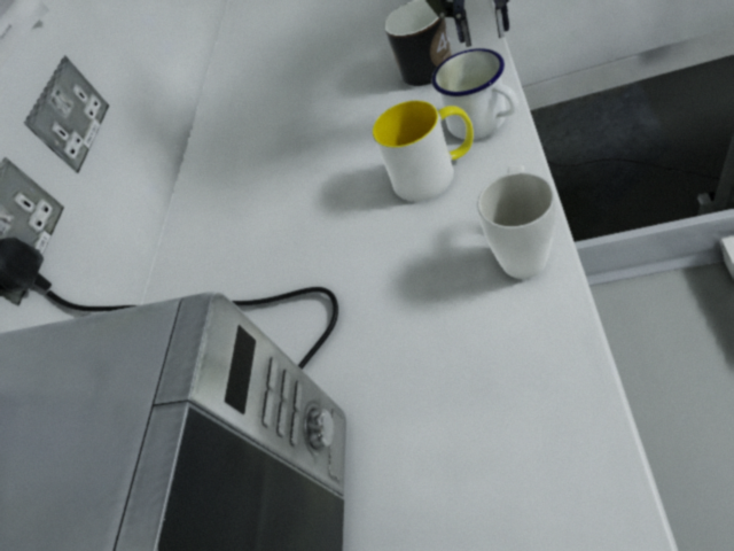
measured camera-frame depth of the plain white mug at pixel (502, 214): 53.9 cm
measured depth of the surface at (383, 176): 71.4 cm
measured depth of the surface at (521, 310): 53.1 cm
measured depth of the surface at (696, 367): 62.8 cm
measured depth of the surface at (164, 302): 33.3 cm
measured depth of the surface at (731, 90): 172.8 cm
